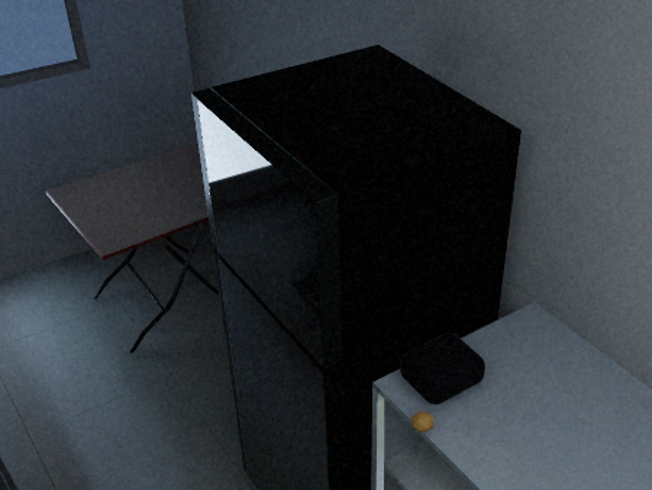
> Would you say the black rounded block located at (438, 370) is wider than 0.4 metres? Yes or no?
No
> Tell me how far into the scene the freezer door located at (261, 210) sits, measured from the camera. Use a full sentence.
The camera sees the freezer door located at (261, 210) at a depth of 2.14 metres.
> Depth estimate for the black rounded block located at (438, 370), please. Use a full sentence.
The distance between the lens and the black rounded block located at (438, 370) is 2.13 metres.
